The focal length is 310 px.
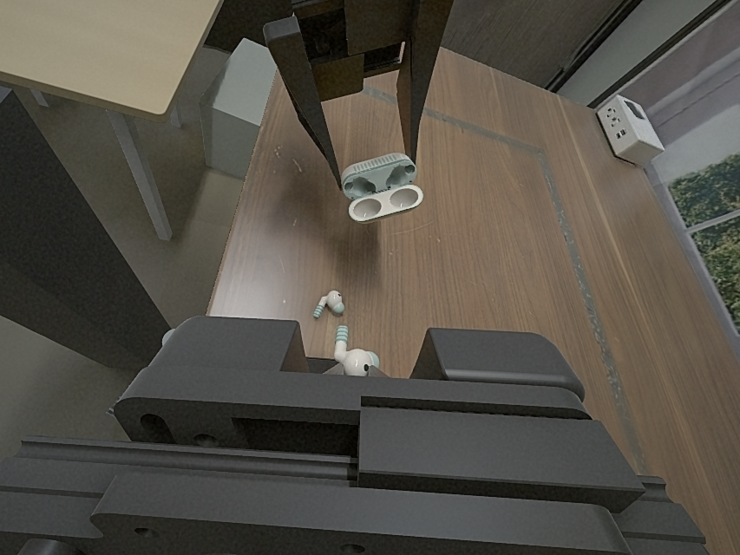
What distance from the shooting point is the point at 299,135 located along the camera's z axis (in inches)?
15.47

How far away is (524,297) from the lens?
0.412 meters

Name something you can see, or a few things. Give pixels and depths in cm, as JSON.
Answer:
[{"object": "white earbud case", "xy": [370, 179], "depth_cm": 25.1}]

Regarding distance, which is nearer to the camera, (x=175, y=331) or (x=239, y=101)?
(x=175, y=331)

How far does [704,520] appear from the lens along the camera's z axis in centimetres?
36.5

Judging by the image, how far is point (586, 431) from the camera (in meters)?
0.039

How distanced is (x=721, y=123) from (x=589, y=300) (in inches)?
19.11

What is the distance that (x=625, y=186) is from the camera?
0.636 meters

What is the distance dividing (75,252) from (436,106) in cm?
60.4

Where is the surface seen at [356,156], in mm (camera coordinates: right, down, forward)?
(-21, -160, 413)

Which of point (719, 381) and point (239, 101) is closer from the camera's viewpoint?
point (719, 381)

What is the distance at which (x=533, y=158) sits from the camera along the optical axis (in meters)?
0.566

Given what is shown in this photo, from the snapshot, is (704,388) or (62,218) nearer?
(62,218)

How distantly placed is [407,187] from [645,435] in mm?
401

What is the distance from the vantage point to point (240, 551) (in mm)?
31

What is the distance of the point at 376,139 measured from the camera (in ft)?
1.451

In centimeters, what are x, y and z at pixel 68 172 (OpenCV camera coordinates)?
(-113.7, -39.8, 108.9)

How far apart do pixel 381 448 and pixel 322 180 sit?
0.371 m
